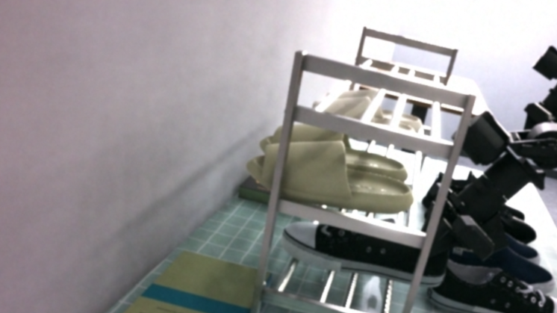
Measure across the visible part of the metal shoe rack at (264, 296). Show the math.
Physical size ≈ 21.7 cm
Opposite edges: (274, 170), (441, 214)
Apparent size = √((441 − 274)² + (214 − 170)²) = 173 px
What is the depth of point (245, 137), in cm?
122.4
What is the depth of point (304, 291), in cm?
94.5
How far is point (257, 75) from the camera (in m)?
1.193
